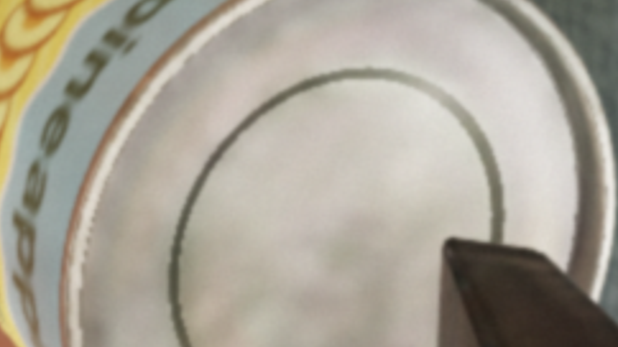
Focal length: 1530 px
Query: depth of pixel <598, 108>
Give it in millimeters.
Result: 170mm from the camera.
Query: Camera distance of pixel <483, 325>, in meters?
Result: 0.131m from the camera.
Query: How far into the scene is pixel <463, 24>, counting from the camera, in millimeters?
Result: The depth is 163mm.
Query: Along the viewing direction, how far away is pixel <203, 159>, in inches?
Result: Somewhere near 6.0in.
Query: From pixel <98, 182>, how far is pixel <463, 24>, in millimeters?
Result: Just about 44mm.
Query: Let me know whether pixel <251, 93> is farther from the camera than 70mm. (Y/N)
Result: Y.
